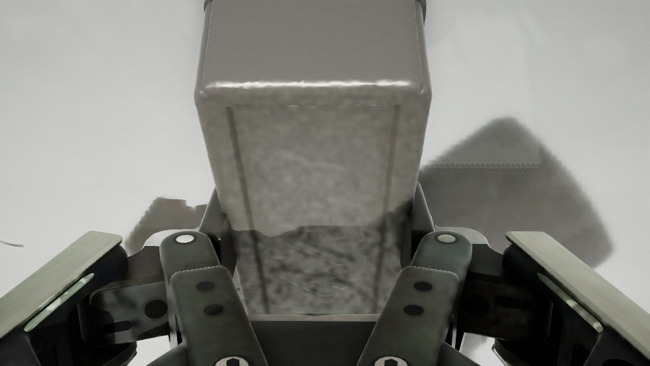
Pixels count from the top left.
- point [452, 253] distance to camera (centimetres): 16.1
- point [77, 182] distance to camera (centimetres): 22.9
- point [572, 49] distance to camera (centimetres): 17.9
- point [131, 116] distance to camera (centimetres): 20.1
